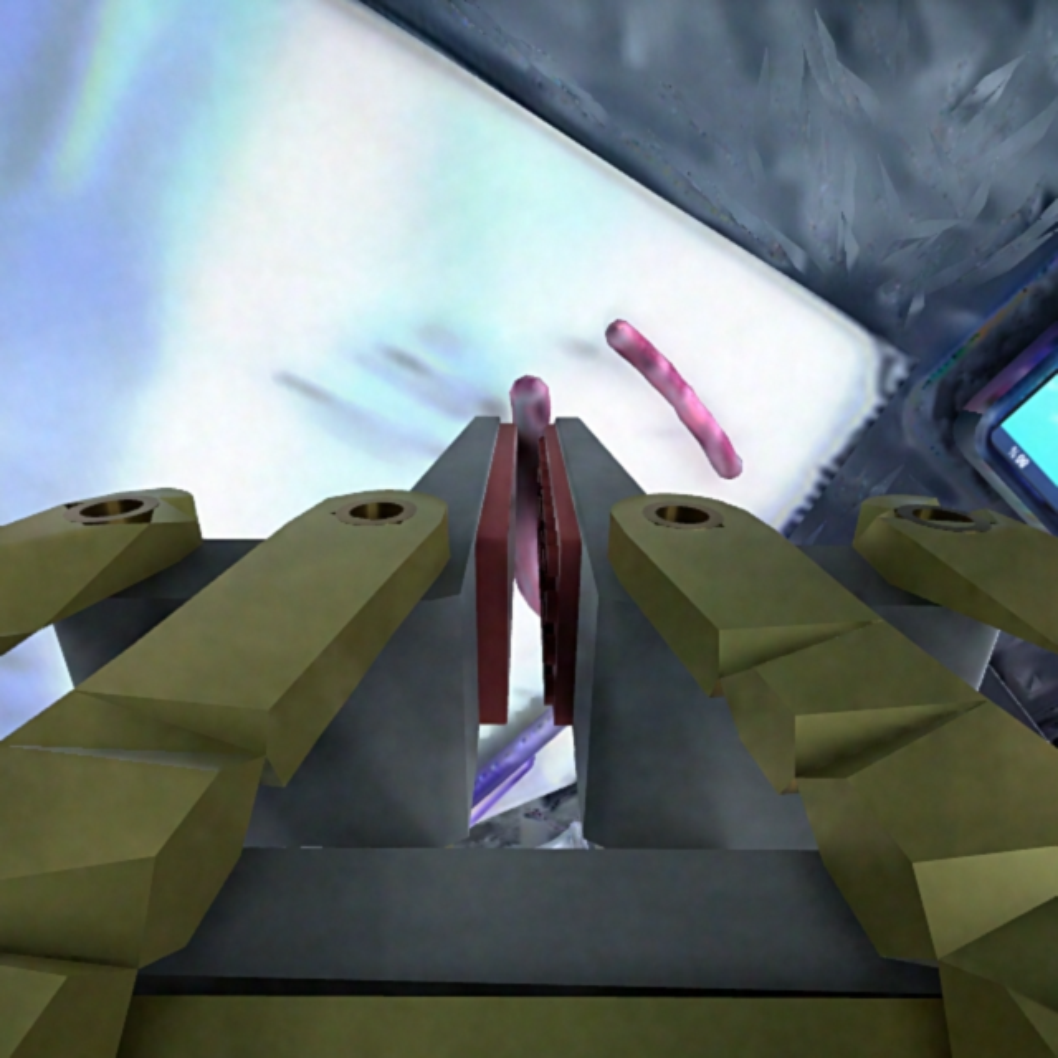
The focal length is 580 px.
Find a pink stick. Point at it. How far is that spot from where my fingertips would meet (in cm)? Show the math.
Where the fingertips would meet: pixel (526, 481), depth ~ 10.7 cm
Pink stick: pixel (696, 424), depth ~ 13.5 cm
Forward = object depth - fingertip depth = 13.5 - 10.7 = 2.8 cm
Right of the fingertips ~ 4.0 cm
Down from the fingertips ~ -1.6 cm
Distance = sqrt(forward**2 + right**2 + down**2) = sqrt(2.8**2 + 4.0**2 + (-1.6)**2) = 5.1 cm
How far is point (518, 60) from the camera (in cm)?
12.0
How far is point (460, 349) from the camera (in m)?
0.132
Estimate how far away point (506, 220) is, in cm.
12.4
